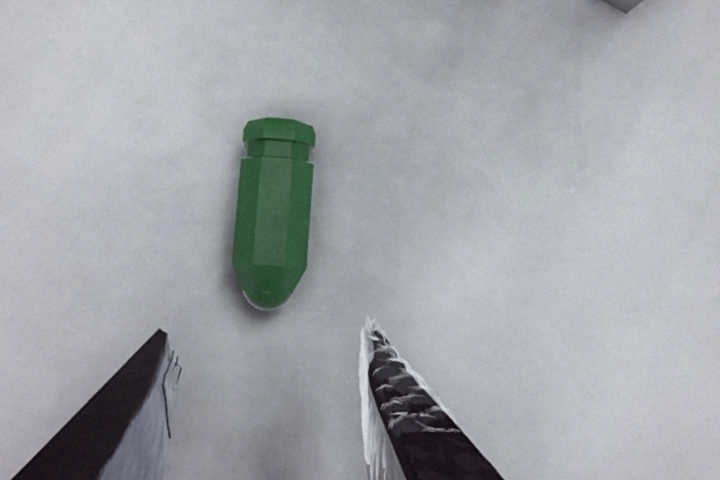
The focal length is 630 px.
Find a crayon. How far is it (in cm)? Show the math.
Location: (268, 252)
Edge pixels: (266, 309), (279, 117)
Size in the image = √((279 − 266)² + (309 − 117)²) = 192 px
Physical size ≈ 4.3 cm
Distance from the camera = focal length × physical size ÷ size in the image = 630 × 4.3 ÷ 192 = 14.1 cm
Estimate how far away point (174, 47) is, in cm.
16.3
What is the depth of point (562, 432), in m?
0.155
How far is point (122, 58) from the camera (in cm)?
16.2
